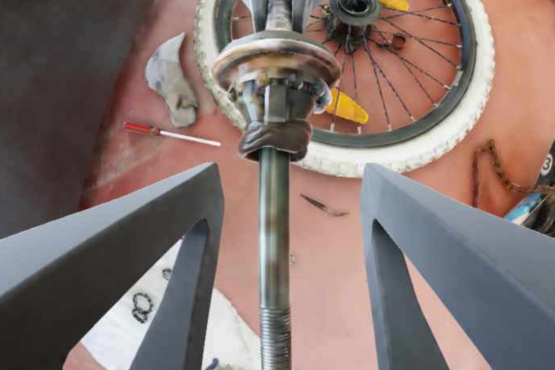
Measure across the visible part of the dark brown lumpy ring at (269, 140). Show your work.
Actual size ~ 2.0 cm
Edges: (239, 141), (310, 140)
Size in the image = sqrt((310 - 239)**2 + (141 - 140)**2) = 71 px
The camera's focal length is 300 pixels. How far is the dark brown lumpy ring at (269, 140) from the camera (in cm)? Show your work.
Distance from the camera = focal length * actual size / size in the image = 300 * 2.0 / 71 = 8.5 cm
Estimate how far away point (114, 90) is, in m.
0.354
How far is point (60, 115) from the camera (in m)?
0.241
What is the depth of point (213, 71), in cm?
8.4
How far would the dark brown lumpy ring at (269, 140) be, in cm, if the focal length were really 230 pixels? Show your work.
Distance from the camera = focal length * actual size / size in the image = 230 * 2.0 / 71 = 6.5 cm
